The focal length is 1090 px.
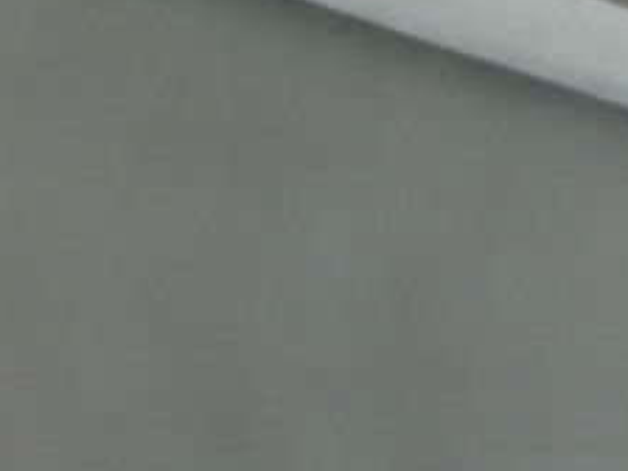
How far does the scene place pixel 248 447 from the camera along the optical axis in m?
0.144

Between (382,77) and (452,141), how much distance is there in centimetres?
1.1

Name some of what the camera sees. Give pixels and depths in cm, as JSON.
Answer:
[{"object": "paper-wrapped stir stick", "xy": [590, 51], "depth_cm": 10.5}]

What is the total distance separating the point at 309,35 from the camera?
0.354ft

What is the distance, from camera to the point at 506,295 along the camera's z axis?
0.127 m

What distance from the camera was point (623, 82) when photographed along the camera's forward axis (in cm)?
10.7

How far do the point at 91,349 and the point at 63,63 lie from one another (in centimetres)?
3.9

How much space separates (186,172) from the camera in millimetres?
118

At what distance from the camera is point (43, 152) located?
0.117 meters

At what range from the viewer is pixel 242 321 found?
0.428 feet

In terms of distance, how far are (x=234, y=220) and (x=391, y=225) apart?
1.7cm

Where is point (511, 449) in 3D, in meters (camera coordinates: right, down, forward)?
(0.026, 0.028, 0.142)

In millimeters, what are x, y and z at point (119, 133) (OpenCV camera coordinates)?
(-21, -11, 115)

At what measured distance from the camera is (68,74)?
4.39 inches
